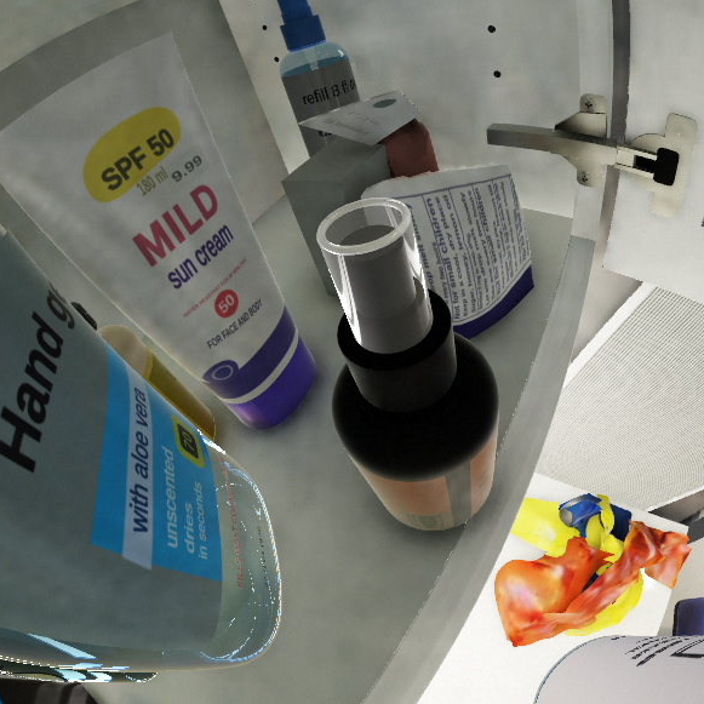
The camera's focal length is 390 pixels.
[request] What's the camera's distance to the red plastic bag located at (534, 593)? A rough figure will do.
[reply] 19 inches
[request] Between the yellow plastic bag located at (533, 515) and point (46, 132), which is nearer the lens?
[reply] point (46, 132)
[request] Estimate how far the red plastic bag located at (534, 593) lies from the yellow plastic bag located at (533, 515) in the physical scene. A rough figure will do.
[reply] 5 inches
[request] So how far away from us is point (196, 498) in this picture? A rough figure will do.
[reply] 4 inches
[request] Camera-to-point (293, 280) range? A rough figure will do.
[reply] 11 inches
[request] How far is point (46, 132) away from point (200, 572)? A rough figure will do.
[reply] 6 inches
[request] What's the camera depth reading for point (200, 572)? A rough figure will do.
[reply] 4 inches
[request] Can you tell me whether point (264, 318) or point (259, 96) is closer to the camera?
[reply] point (264, 318)
